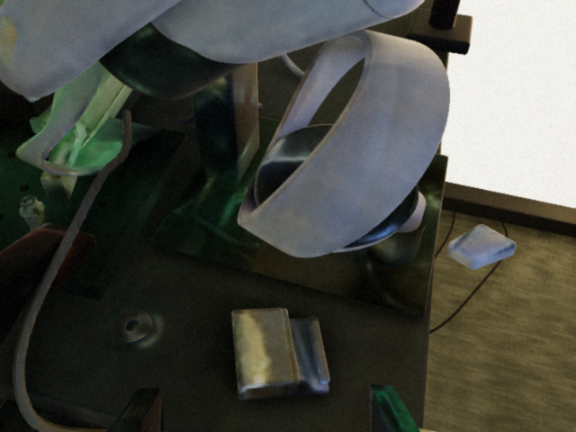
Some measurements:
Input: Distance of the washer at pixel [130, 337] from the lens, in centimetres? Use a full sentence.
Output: From the lens, the washer at pixel [130, 337] is about 25.8 cm away.
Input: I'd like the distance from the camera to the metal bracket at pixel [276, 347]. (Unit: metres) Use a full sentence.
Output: Measured from the camera, the metal bracket at pixel [276, 347] is 0.244 m away.
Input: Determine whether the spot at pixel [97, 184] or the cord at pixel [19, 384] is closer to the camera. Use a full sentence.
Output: For the spot at pixel [97, 184] versus the cord at pixel [19, 384], closer to the camera is the cord at pixel [19, 384].
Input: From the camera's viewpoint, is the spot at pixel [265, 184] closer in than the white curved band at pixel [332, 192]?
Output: No
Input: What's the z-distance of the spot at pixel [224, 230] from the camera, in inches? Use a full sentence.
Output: The spot at pixel [224, 230] is at a depth of 12.1 in.
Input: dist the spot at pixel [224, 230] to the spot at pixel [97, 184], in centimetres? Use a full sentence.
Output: distance from the spot at pixel [224, 230] to the spot at pixel [97, 184] is roughly 7.4 cm
